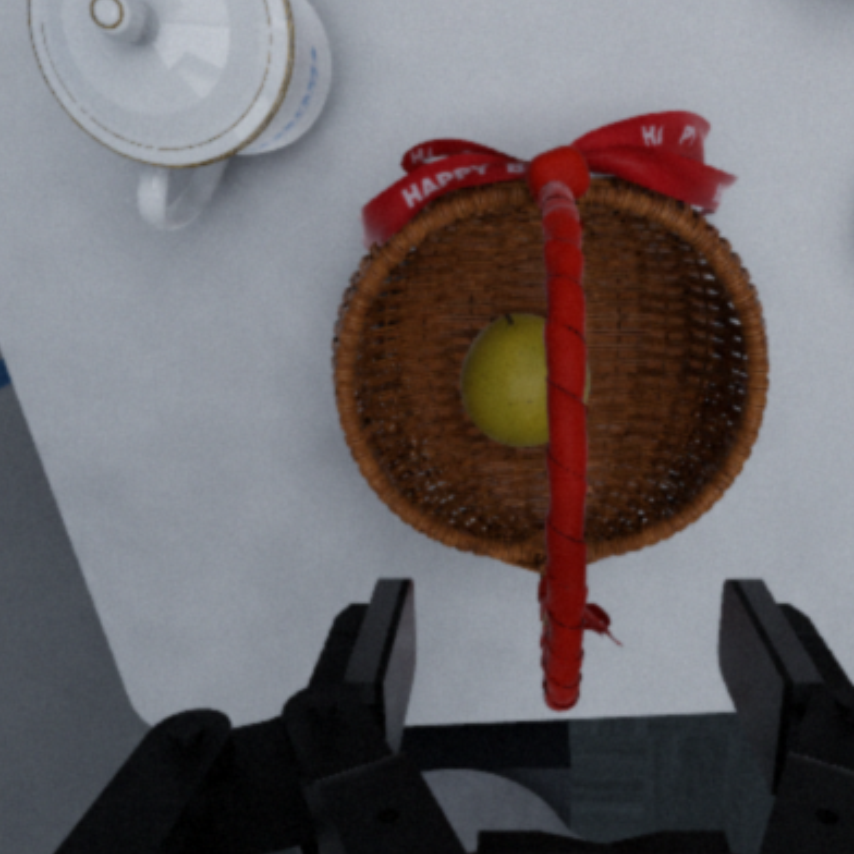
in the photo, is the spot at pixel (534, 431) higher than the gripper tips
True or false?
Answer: True.
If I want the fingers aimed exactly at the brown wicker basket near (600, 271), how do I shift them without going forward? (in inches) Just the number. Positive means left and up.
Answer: [-1.2, 1.5]
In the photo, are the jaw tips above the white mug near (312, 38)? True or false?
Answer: False.
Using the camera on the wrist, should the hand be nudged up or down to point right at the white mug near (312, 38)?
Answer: up
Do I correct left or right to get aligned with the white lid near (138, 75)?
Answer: left
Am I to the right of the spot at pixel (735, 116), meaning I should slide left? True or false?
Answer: False.
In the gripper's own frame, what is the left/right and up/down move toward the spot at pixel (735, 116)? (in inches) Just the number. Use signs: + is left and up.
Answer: [-3.7, 4.3]
